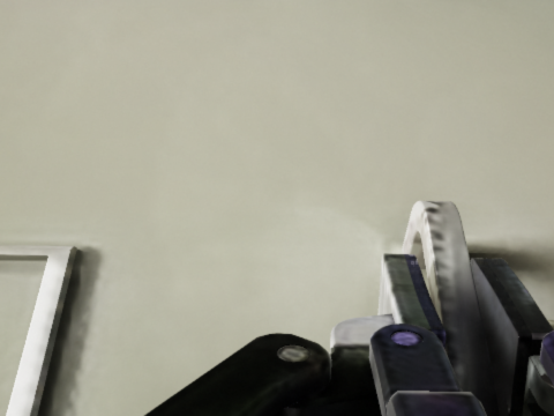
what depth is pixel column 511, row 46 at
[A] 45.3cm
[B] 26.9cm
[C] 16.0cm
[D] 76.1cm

B

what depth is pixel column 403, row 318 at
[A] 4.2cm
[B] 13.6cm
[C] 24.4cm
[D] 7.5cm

B

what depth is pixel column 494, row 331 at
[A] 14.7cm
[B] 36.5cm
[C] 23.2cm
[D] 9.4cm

A

